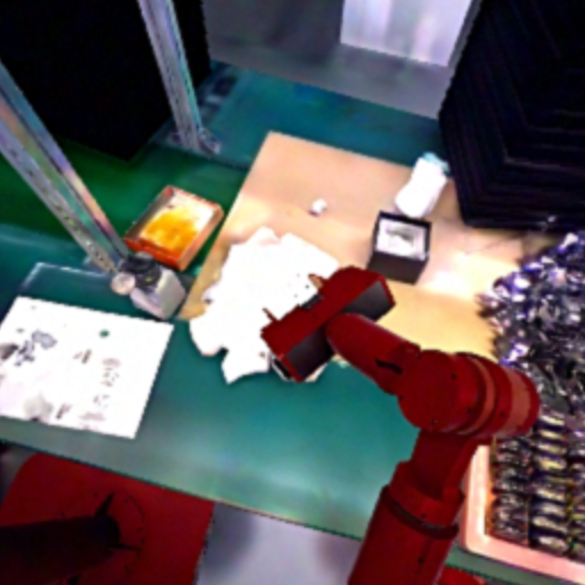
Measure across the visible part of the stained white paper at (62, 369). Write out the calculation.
Actual size ≈ 20.2 cm
Edges: (52, 424), (74, 306)
Apparent size = √((74 - 52)² + (424 - 306)²) = 120 px
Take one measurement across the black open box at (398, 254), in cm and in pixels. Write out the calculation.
Actual size ≈ 12.4 cm
Edges: (393, 280), (406, 217)
Apparent size = √((406 - 393)² + (280 - 217)²) = 64 px
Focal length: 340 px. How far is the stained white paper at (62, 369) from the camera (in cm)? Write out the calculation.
Depth = focal length · actual size / apparent size = 340 · 20.2 / 120 = 57.2 cm
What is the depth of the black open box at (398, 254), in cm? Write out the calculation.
Depth = focal length · actual size / apparent size = 340 · 12.4 / 64 = 65.9 cm
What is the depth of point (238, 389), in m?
0.562
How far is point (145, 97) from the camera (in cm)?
70.7
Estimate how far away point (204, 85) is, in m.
0.853
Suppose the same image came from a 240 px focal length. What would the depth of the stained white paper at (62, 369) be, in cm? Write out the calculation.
Depth = focal length · actual size / apparent size = 240 · 20.2 / 120 = 40.4 cm
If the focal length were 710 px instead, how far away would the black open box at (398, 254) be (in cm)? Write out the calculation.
Depth = focal length · actual size / apparent size = 710 · 12.4 / 64 = 137.6 cm
